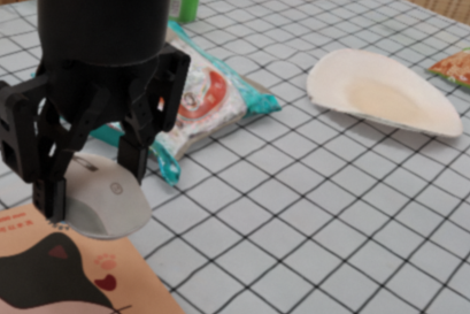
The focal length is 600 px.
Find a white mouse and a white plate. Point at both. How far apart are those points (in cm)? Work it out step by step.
White mouse: at (113, 198), depth ~ 39.9 cm
White plate: at (392, 100), depth ~ 78.1 cm
Difference across the image ~ 34.3 cm
Depth difference = 78.1 - 39.9 = 38.2 cm
Straight-line distance = sqrt(difference across the image**2 + depth difference**2) = sqrt(34.3**2 + 38.2**2) = 51.3 cm
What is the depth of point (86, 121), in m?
0.364
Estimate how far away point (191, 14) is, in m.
0.878
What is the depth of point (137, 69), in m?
0.377
